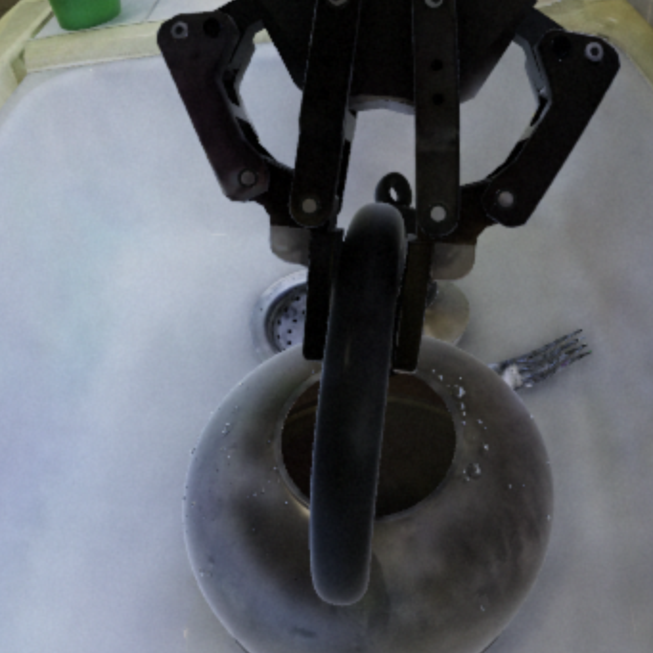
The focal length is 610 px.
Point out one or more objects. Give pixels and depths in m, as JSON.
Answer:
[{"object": "silver utensil", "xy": [517, 383], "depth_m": 0.406}, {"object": "kettle", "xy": [429, 550], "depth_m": 0.221}]

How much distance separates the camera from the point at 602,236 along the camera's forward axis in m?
0.414

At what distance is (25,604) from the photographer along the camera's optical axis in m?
0.325

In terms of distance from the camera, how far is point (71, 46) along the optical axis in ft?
1.400

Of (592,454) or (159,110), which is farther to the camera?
(159,110)

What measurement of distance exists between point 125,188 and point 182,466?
0.257 m

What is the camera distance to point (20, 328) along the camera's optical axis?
0.390 metres

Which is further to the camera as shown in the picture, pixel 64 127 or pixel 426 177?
pixel 64 127

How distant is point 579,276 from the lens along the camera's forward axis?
442 millimetres

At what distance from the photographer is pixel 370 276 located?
0.162m

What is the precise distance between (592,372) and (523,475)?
0.611 ft

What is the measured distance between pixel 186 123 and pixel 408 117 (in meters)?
0.182

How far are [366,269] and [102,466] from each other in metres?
0.302

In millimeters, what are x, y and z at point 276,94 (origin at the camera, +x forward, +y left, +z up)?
(450, 37, 180)

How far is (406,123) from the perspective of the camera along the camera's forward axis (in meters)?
0.466

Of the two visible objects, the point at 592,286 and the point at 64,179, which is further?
the point at 64,179

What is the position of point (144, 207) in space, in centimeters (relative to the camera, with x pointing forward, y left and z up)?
(52.4, 16.4, 10.6)

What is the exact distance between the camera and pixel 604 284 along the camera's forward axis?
40.6 cm
